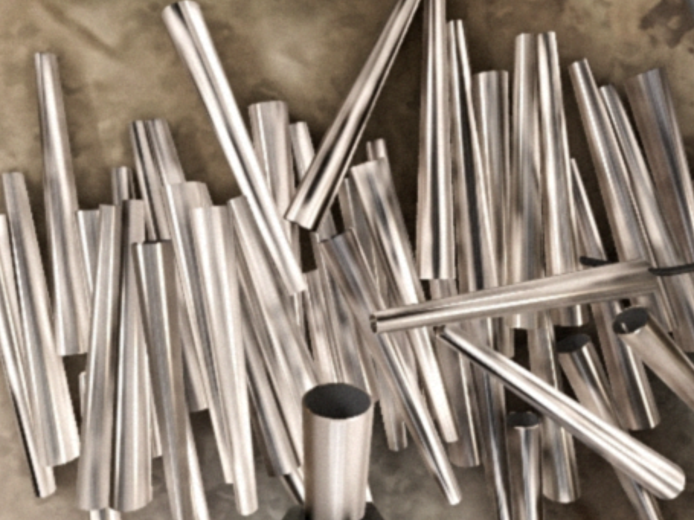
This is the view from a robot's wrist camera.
Work out how far the shiny tube @ <652, 84> is from the camera's viewpoint. Measure in cm. Digits only. Answer: 27.1
i need the depth for point <176, 282>
Measure in cm. Digits only. Answer: 26.3
camera to point <119, 138> distance pls
Measure in cm. Digits only. Answer: 27.7
Estimate depth: point <325, 141>. Measure in cm. Digits only. Answer: 26.0
What depth does the camera see point <253, 83> at? Measure in cm. Digits only. Answer: 27.8
please estimate depth for point <426, 150>
Measure in cm. Digits only. Answer: 26.6
